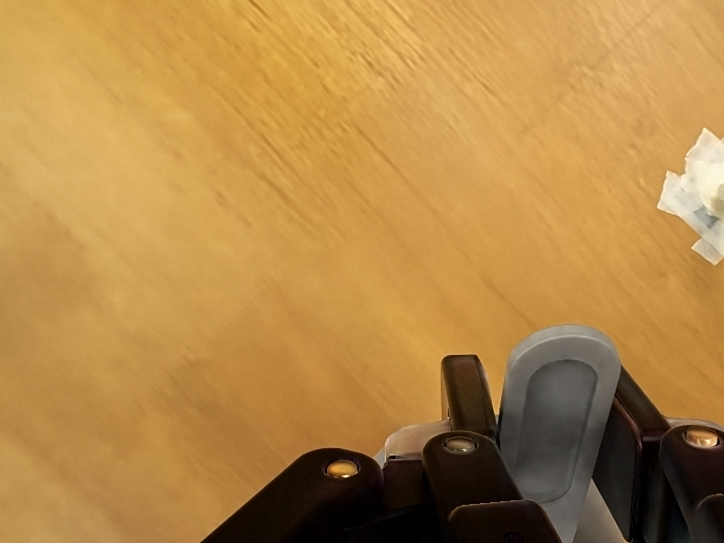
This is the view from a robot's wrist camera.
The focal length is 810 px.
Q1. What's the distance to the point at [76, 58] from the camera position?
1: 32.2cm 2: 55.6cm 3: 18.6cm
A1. 1: 32.2cm

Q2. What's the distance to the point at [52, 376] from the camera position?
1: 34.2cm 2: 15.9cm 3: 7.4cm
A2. 1: 34.2cm

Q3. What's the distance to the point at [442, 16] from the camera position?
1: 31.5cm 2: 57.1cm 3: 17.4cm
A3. 1: 31.5cm

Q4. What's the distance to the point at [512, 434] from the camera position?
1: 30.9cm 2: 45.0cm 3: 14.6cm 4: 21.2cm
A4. 3: 14.6cm

